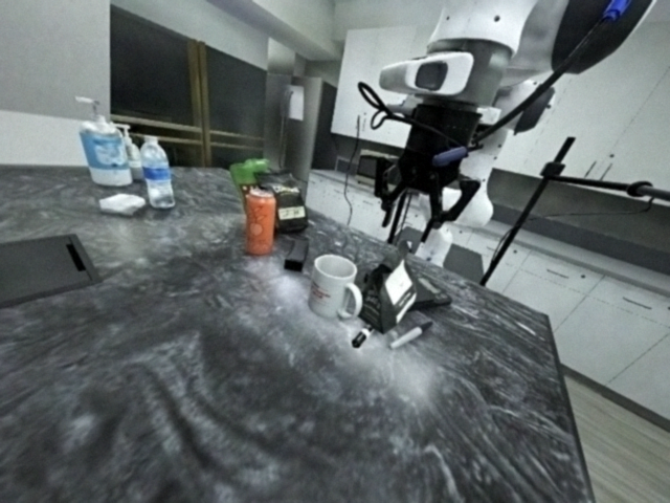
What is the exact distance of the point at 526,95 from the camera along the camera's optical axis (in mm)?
518

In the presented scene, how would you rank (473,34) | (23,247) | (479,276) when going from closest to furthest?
(473,34), (23,247), (479,276)

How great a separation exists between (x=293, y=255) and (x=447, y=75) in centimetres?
43.9

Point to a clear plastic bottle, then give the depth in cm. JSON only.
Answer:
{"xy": [150, 167], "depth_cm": 63.8}

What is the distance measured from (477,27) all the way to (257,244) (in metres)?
0.511

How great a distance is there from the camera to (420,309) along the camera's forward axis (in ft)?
1.648

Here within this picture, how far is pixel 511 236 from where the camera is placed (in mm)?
1026

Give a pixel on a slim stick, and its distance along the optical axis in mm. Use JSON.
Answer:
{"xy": [392, 346], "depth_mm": 384}

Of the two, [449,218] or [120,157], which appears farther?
[120,157]

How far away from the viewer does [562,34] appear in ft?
0.752

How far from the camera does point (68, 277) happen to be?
0.389 m

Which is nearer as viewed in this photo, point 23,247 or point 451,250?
point 23,247

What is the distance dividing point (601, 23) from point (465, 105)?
0.103 m

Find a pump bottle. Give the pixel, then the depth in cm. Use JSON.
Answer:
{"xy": [105, 156], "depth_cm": 73.1}

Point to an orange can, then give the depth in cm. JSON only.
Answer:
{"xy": [261, 225], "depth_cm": 53.0}

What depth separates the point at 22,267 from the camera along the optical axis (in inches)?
15.26

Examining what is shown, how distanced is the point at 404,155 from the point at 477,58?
0.115m

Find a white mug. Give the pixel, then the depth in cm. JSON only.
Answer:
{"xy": [324, 290], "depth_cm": 39.8}

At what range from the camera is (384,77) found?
0.806ft

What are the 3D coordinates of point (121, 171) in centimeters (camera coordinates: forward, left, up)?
(77.9, 74.5, 28.0)

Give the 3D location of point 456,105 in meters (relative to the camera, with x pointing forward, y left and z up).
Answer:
(0.243, -0.133, 0.159)

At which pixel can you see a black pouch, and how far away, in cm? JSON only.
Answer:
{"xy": [386, 289], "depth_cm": 38.5}

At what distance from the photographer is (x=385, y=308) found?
382mm
